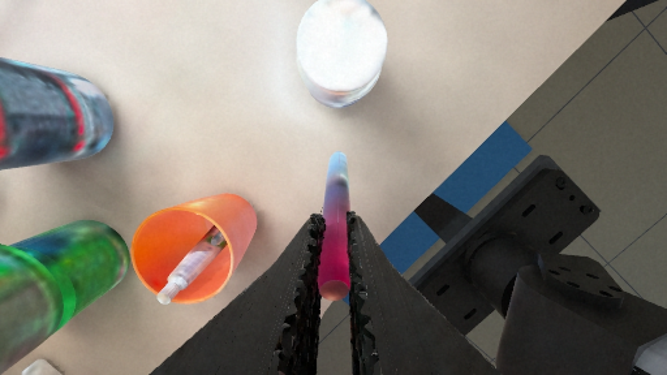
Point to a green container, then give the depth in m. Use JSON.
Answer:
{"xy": [104, 257], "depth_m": 0.267}

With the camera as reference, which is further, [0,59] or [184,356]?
[0,59]

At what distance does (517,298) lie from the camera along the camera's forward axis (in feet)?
0.560

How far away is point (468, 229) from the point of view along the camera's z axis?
0.279m

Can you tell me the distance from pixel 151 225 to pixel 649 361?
0.290 meters

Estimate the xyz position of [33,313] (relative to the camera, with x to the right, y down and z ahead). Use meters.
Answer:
(-0.212, 0.089, 0.198)

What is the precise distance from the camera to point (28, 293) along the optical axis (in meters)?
0.197

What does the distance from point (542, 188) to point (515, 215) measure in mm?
34

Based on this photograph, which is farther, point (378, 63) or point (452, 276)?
point (452, 276)

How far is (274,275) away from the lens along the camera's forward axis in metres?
0.060

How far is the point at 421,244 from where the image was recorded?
106.6 centimetres

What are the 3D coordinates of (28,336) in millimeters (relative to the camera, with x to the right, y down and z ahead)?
(-214, 105, 196)

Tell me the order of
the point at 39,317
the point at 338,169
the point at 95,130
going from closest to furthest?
the point at 338,169 → the point at 39,317 → the point at 95,130

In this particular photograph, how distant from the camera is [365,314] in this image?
48mm

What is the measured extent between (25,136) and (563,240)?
0.446 m

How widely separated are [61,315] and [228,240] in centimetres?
15.8

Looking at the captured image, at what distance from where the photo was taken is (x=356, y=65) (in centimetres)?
16.0

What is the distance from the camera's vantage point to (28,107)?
0.628 ft
